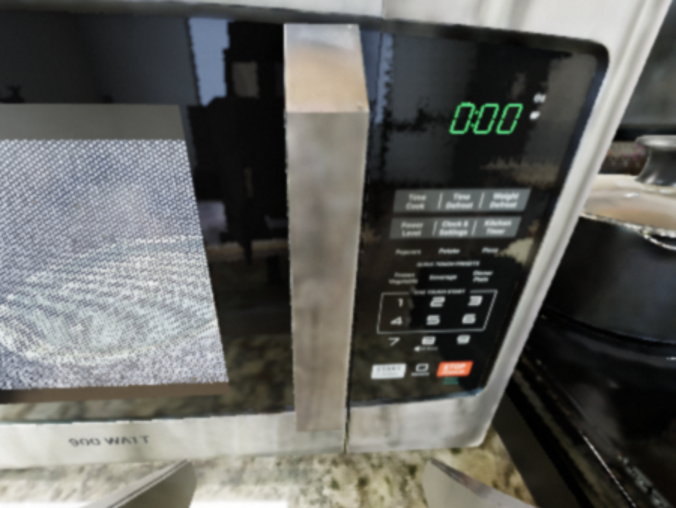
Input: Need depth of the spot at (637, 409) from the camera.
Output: 23.4 cm
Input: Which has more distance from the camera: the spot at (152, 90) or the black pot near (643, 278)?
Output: the black pot near (643, 278)
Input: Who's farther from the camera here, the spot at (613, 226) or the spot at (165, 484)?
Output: the spot at (613, 226)
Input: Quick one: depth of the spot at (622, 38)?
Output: 13.9 cm
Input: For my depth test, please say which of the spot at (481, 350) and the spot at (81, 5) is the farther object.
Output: the spot at (481, 350)
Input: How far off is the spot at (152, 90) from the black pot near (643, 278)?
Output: 33.3 cm
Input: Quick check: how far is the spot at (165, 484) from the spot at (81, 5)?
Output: 14.3 cm
